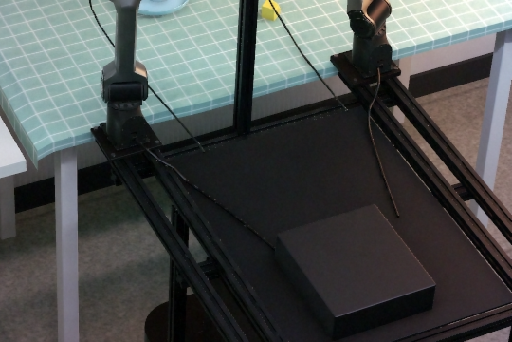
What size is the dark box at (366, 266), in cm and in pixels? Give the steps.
Real size ≈ 24.5 cm
Opposite edges: (296, 290), (411, 252)
Size in pixels = √((411 − 296)² + (290 − 252)²) = 121 px
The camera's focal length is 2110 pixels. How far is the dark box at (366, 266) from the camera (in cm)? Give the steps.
Depth = focal length × real size ÷ size in pixels = 2110 × 24.5 ÷ 121 = 427.2 cm
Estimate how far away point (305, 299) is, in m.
4.240
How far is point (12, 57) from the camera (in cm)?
476.5
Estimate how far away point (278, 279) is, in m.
4.295
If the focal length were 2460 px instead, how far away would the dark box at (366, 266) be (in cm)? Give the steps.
Depth = focal length × real size ÷ size in pixels = 2460 × 24.5 ÷ 121 = 498.1 cm
